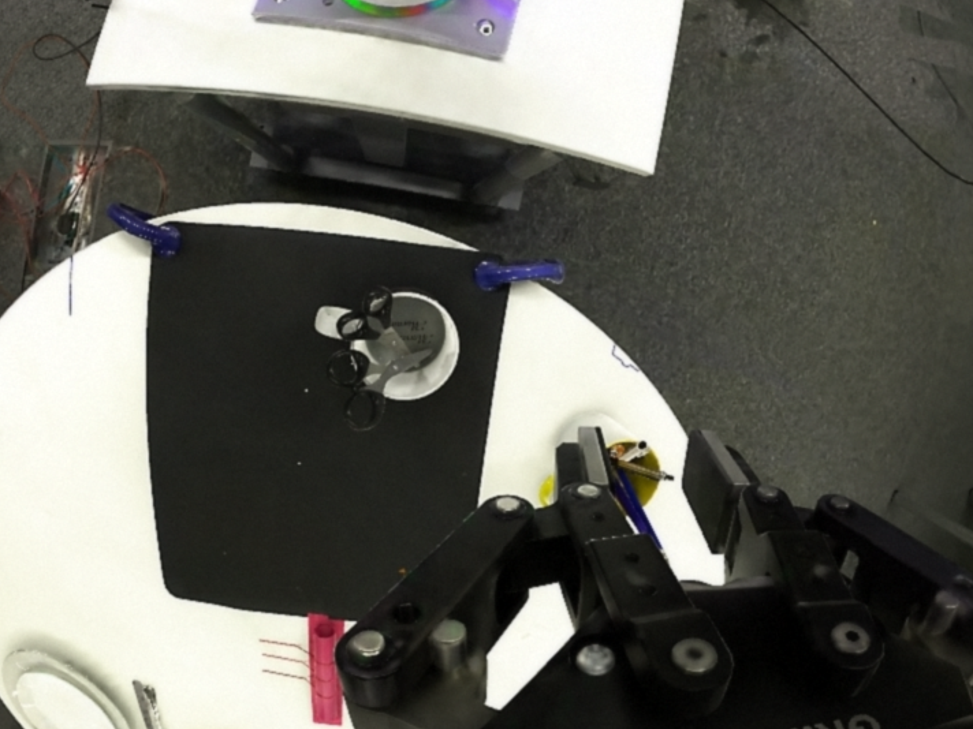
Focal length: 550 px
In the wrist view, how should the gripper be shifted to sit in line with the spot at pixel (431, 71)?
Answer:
13.1 centimetres left / 20.3 centimetres up.
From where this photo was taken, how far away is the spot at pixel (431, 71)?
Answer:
44.9 centimetres.
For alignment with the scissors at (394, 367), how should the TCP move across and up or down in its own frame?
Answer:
15.4 centimetres left / 6.2 centimetres down.
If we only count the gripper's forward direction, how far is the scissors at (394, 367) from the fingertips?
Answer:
28.3 centimetres.
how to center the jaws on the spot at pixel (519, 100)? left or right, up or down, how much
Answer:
4.8 centimetres left / 17.4 centimetres up.
